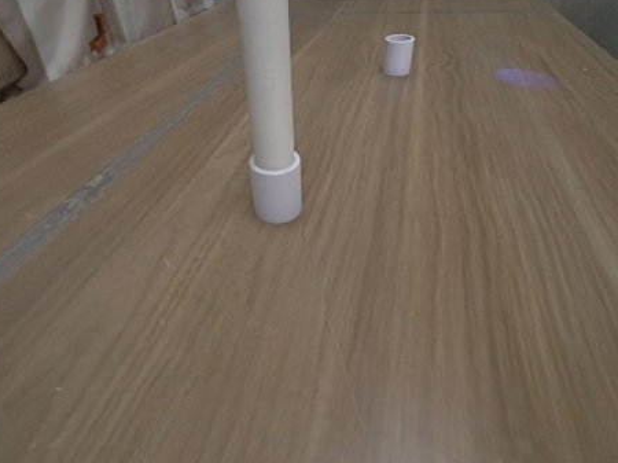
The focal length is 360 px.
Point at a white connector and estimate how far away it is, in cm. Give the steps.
Pixel: (396, 50)
Edge pixels: (395, 76), (400, 34)
Span in the image = √((400 − 395)² + (76 − 34)²) = 42 px
Physical span ≈ 5.4 cm
Depth = focal length × physical span / span in the image = 360 × 5.4 / 42 = 46.3 cm
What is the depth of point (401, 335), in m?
0.18
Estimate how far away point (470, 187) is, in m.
0.27
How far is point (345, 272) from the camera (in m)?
0.21
